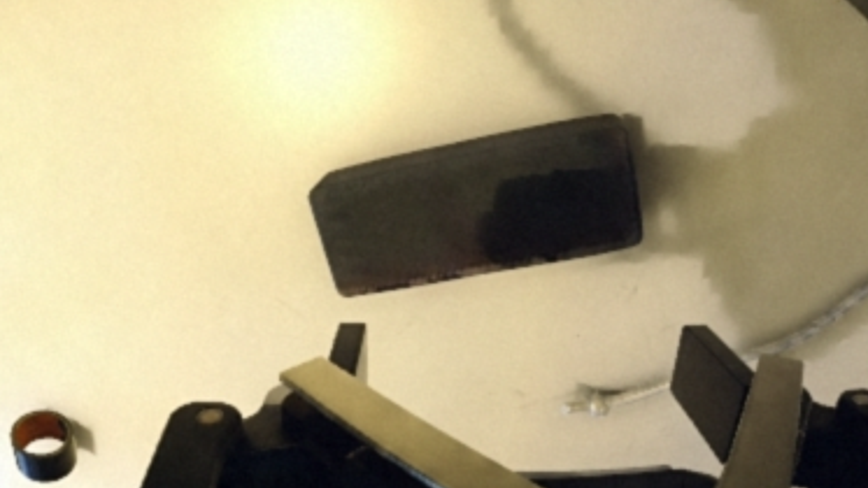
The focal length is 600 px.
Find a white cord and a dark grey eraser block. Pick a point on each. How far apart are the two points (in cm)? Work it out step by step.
White cord: at (855, 296), depth: about 23.1 cm
Dark grey eraser block: at (387, 203), depth: about 22.9 cm
Gap across the image: about 22.3 cm
Depth gap = 23.1 - 22.9 = 0.2 cm
Distance = sqrt(gap across the image^2 + depth gap^2) = sqrt(22.3^2 + 0.2^2) = 22.3 cm
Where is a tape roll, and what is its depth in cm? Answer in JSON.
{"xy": [59, 458], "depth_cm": 33.8}
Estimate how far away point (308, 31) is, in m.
0.234
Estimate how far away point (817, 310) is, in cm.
24.2
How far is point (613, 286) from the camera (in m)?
0.257
